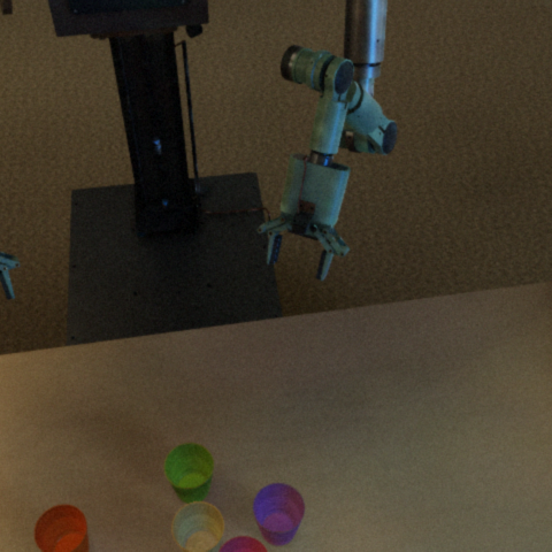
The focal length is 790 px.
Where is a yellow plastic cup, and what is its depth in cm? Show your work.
Position in the image: (196, 533)
Endpoints: (171, 526), (223, 526)
Apparent size = 223 − 171 = 52 px
Physical size ≈ 7.8 cm
Distance from the camera = focal length × physical size / apparent size = 790 × 7.8 / 52 = 118.5 cm
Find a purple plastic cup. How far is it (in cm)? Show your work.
Position in the image: (284, 516)
Endpoints: (278, 483), (278, 546)
Apparent size = 546 − 483 = 63 px
Physical size ≈ 9.7 cm
Distance from the camera = focal length × physical size / apparent size = 790 × 9.7 / 63 = 121.6 cm
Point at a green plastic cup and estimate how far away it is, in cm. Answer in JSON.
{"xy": [185, 468], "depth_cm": 128.2}
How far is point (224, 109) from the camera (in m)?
3.031
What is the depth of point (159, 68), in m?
1.809
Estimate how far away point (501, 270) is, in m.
2.490
